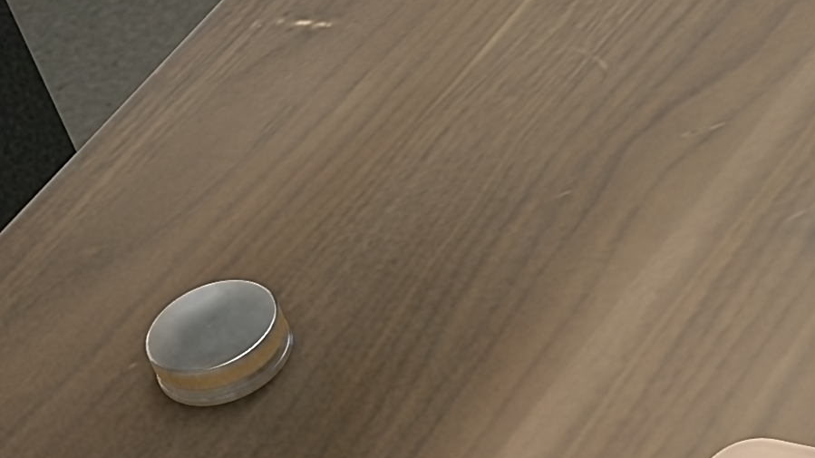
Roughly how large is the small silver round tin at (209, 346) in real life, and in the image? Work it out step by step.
Physical span ≈ 3.9 cm
Edge pixels: (156, 373), (281, 312)
Span in pixels = √((281 − 156)² + (373 − 312)²) = 139 px
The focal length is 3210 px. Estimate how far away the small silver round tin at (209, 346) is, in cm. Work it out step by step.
Depth = focal length × physical span / span in pixels = 3210 × 3.9 / 139 = 90.1 cm
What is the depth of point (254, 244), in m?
0.940
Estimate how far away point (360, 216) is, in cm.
93.6
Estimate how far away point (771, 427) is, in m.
0.826
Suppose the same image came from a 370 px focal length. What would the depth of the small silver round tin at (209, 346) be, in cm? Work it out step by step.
Depth = focal length × physical span / span in pixels = 370 × 3.9 / 139 = 10.4 cm
